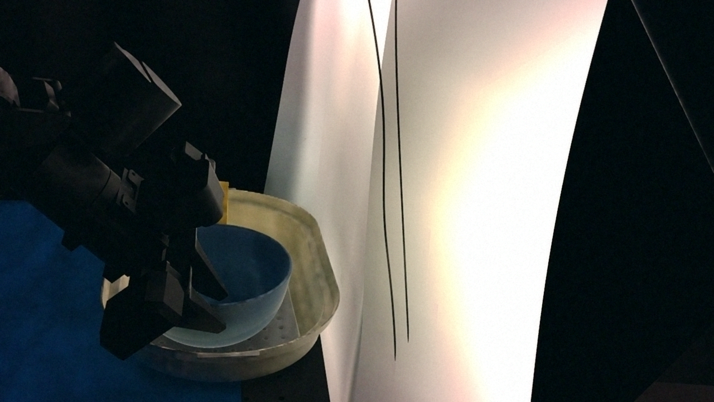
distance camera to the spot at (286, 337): 79.4 cm
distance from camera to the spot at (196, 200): 61.4 cm
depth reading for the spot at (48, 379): 71.8 cm
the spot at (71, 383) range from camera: 71.6 cm
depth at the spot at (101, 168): 61.9 cm
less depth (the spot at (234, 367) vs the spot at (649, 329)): the spot at (234, 367)
